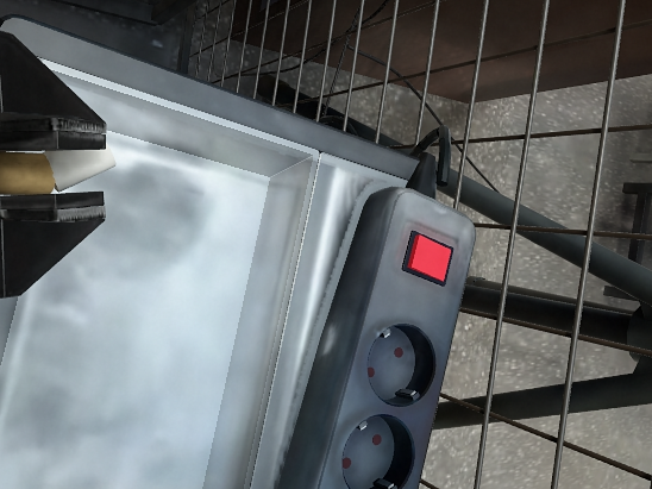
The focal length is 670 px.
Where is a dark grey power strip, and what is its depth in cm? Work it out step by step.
Pixel: (372, 480)
Endpoints: (316, 350), (442, 386)
Size in pixels = √((442 − 316)² + (386 − 350)²) = 131 px
Physical size ≈ 6.4 cm
Distance from the camera = focal length × physical size ÷ size in pixels = 670 × 6.4 ÷ 131 = 32.7 cm
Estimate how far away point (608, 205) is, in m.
1.677
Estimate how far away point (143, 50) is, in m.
1.001
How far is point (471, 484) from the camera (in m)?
1.449
